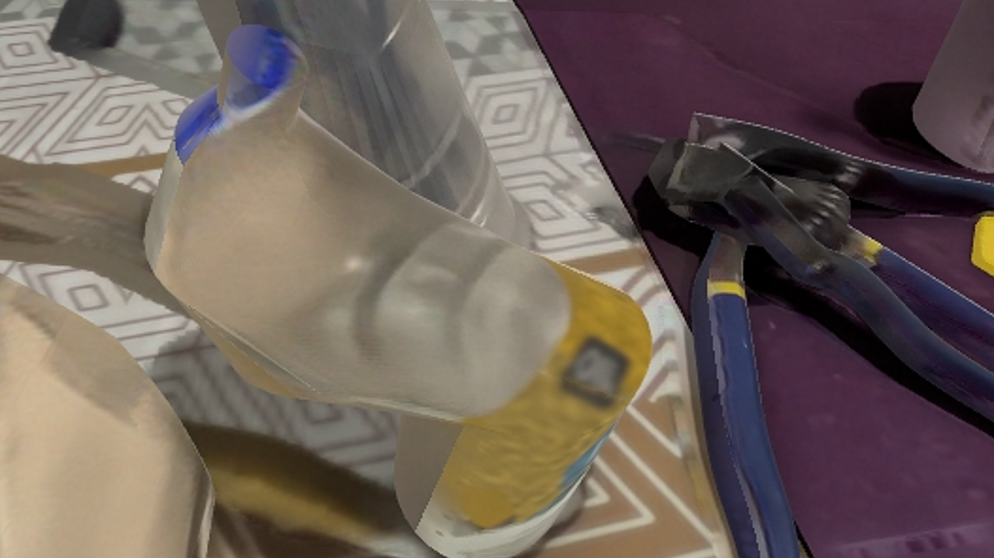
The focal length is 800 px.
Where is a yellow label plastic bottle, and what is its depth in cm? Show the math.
Pixel: (340, 313)
Opposite edges: (169, 148), (590, 466)
Size in the image = √((590 − 169)² + (466 − 148)²) = 528 px
True size ≈ 13.1 cm
Depth = focal length × true size / size in the image = 800 × 13.1 / 528 = 19.8 cm
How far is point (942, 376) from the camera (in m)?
0.271
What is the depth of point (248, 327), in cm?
20.0
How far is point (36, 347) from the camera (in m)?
0.220
